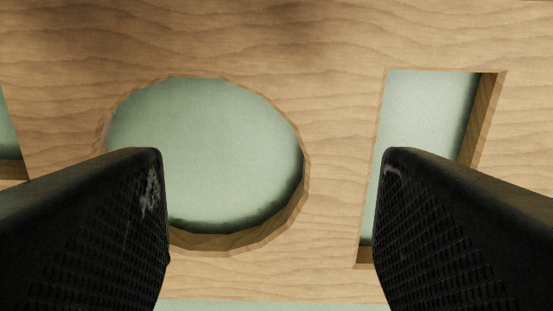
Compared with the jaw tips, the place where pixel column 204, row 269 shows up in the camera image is lower.
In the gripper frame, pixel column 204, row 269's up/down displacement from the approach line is 5.9cm down.
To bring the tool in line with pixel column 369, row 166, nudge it right.
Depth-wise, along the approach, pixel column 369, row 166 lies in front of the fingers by 5.1cm.
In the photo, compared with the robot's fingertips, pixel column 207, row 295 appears lower.
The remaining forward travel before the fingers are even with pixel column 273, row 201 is 6.8cm.
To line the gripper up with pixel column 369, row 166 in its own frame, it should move 3.0cm to the right and 1.6cm down.
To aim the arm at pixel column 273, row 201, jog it 0.0cm to the right and 3.7cm down.
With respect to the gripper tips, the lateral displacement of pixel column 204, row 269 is 2.4cm to the left.
